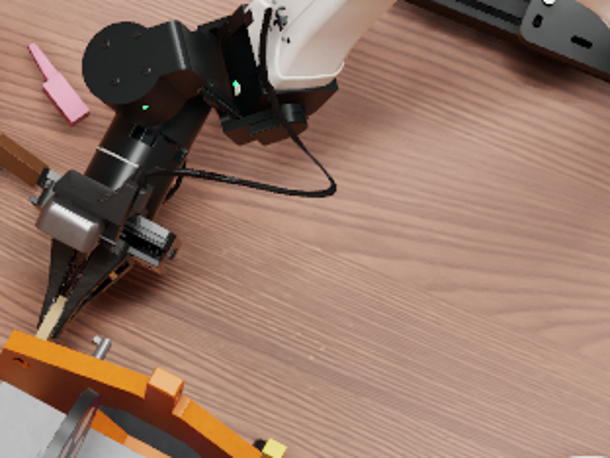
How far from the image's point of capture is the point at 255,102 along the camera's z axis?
7.434 feet

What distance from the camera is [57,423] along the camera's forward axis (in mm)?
2128

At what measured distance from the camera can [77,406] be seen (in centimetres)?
203.1

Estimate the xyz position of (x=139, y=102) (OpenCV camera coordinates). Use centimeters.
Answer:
(-10.8, -8.3, 222.7)

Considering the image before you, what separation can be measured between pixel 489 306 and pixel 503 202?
3.10 inches

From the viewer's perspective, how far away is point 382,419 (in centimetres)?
238.7

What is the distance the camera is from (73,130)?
243.1 centimetres

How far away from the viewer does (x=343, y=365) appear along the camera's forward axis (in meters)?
2.396

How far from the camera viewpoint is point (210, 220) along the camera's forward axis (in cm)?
242.0

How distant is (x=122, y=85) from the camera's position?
2226mm

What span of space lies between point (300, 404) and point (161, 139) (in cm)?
22.5

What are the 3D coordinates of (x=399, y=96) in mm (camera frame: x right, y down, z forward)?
(69, -96, 2462)
